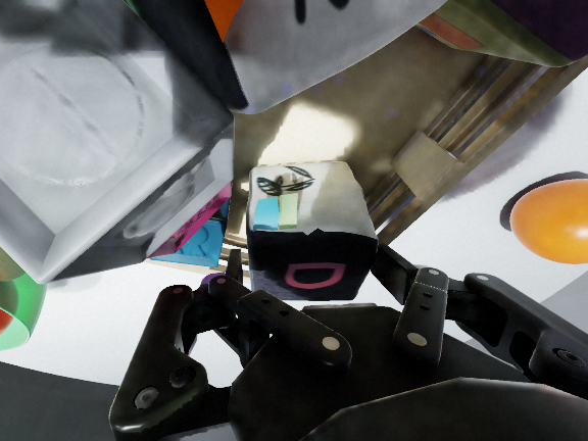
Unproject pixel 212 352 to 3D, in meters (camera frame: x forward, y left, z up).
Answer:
(0.457, 0.168, -0.264)

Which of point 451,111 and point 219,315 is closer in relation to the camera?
point 219,315

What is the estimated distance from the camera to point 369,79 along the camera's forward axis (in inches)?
6.46

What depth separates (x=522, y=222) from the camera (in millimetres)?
243

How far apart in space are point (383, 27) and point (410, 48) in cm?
12.1

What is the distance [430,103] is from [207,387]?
208 millimetres

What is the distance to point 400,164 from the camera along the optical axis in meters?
0.199

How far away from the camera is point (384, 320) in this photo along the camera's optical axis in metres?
0.094

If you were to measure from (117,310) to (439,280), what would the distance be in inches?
15.72

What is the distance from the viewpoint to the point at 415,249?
0.996 ft

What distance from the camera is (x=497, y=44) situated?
0.347 ft

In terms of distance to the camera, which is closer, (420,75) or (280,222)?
(280,222)

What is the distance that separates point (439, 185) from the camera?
16.9 centimetres

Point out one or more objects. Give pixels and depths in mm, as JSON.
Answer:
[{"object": "grey box", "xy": [50, 86], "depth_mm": 46}]

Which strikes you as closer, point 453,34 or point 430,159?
point 453,34

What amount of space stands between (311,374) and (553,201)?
26.1 centimetres

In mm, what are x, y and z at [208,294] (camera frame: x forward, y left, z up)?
(106, 41, -34)

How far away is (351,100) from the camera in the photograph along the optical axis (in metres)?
0.171
